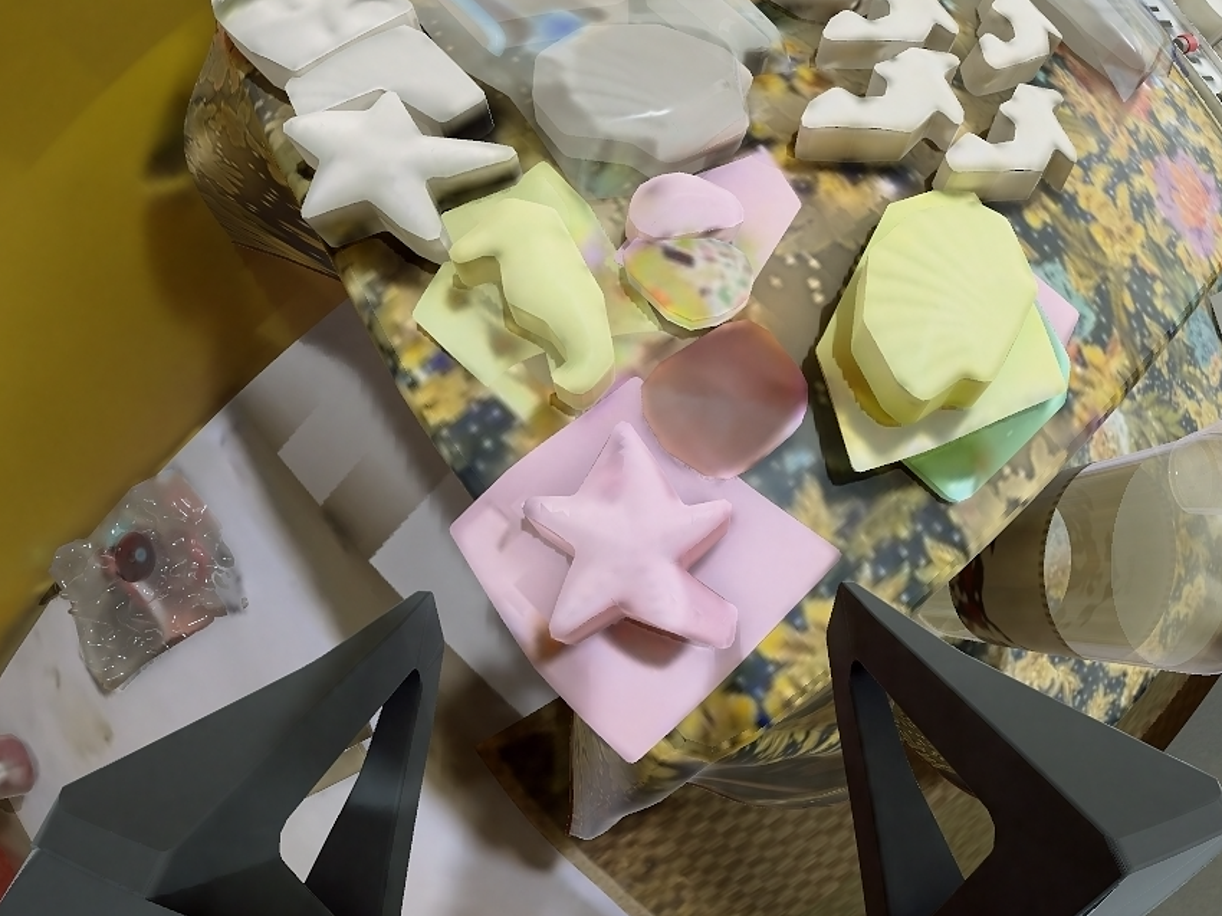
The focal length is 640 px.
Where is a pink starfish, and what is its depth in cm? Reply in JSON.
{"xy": [677, 596], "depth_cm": 15.7}
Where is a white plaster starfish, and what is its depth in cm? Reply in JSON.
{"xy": [409, 158], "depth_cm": 17.0}
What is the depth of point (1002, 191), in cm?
19.3
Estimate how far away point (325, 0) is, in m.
0.177
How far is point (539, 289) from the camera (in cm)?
16.8
